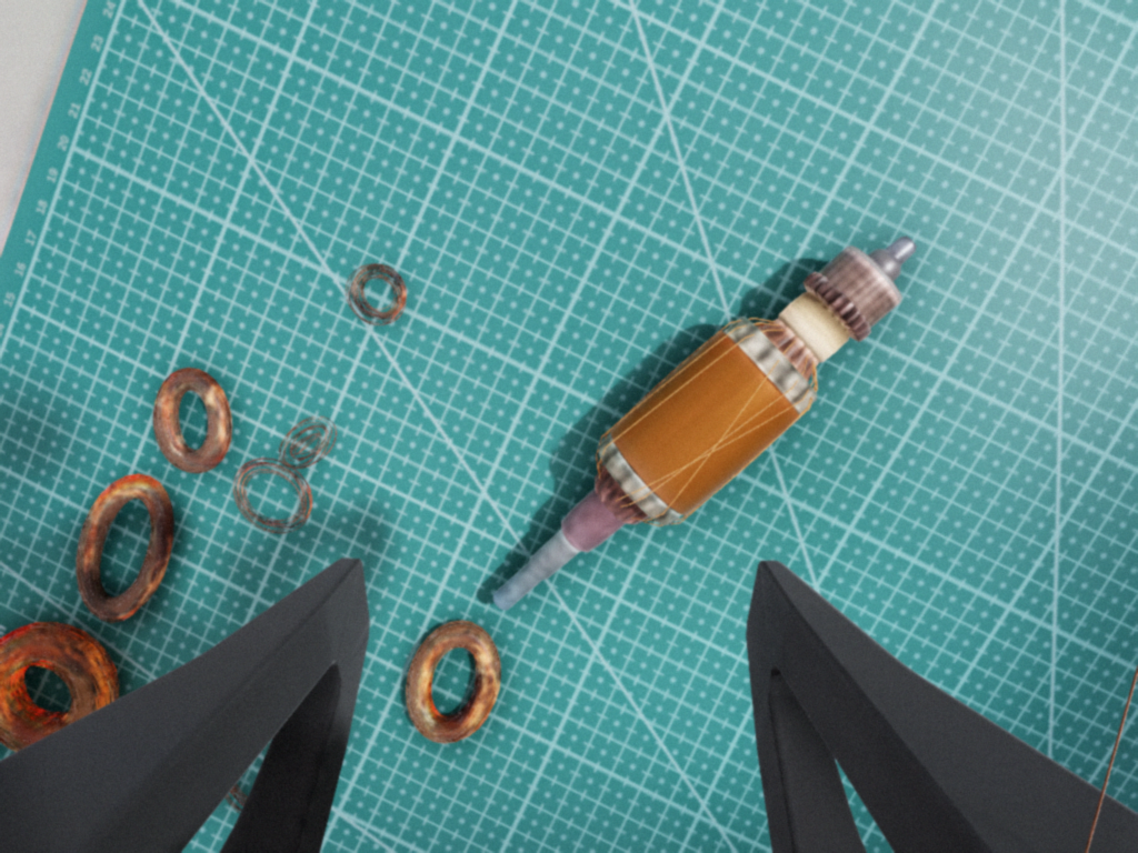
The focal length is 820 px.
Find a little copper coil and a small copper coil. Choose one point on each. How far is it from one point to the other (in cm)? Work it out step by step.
Little copper coil: at (388, 315), depth ~ 24.4 cm
Small copper coil: at (178, 380), depth ~ 24.6 cm
Gap in the image plane ~ 6.6 cm
Depth gap = 24.6 - 24.4 = 0.2 cm
Straight-line distance = sqrt(gap in the image plane**2 + depth gap**2) = sqrt(6.6**2 + 0.2**2) = 6.6 cm
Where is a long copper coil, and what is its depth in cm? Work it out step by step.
Pixel: (153, 490)
Edges: (103, 620), (145, 475)
Span in pixels = sqrt((145 - 103)**2 + (620 - 475)**2) = 151 px
True span ~ 4.9 cm
Depth = focal length * true span / span in pixels = 820 * 4.9 / 151 = 26.6 cm
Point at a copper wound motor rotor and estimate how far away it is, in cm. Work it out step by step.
Pixel: (729, 424)
Edges: (499, 608), (910, 238)
Span in pixels = sqrt((910 - 499)**2 + (608 - 238)**2) = 553 px
True span ~ 15.2 cm
Depth = focal length * true span / span in pixels = 820 * 15.2 / 553 = 22.5 cm
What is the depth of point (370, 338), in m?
0.246
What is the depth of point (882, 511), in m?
0.242
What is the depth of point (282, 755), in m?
0.102
